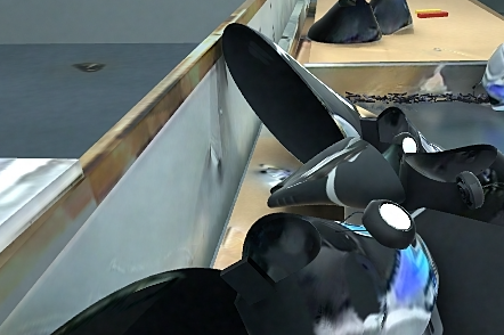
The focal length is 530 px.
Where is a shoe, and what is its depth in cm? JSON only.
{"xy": [263, 65], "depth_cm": 70.5}
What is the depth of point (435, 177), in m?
0.451
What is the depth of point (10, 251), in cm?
24.2
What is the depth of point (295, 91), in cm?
73.0
